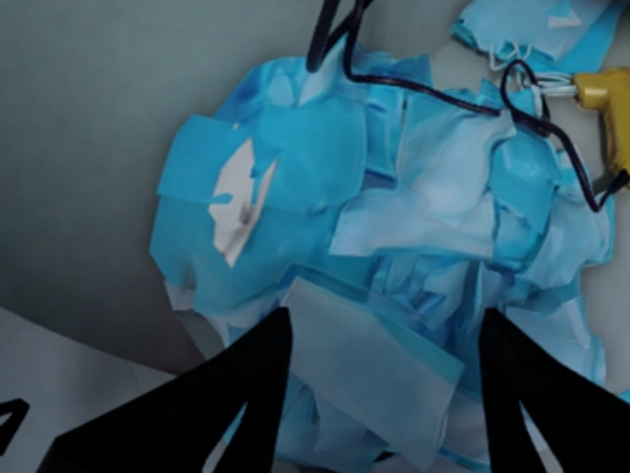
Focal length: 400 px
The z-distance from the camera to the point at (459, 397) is 17.8 centimeters.
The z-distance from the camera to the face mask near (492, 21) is 29.1 centimeters.
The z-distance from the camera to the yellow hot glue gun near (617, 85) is 22.8 centimeters.
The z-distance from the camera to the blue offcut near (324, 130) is 17.5 centimeters.
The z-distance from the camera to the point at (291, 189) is 17.0 centimeters.
